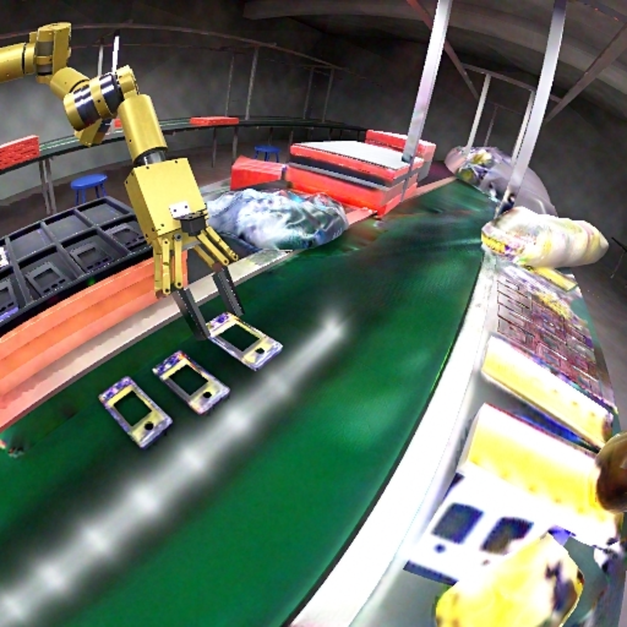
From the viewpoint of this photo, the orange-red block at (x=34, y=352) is 0.30 m away.
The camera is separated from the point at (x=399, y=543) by 0.24 m.
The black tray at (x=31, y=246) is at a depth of 0.41 m.
